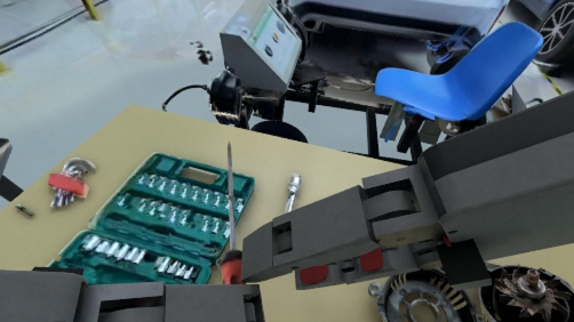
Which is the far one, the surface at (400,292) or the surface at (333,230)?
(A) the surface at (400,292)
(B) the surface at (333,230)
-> A
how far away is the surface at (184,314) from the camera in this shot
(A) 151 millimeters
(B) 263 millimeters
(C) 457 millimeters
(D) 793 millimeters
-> A
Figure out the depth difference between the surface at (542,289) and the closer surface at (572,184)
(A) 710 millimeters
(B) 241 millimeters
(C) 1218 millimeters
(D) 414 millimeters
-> B
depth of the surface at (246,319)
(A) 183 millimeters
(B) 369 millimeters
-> A
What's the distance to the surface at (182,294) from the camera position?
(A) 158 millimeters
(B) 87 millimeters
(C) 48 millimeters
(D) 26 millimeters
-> A
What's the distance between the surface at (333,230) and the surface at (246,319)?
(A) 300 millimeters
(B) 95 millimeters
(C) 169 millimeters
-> B
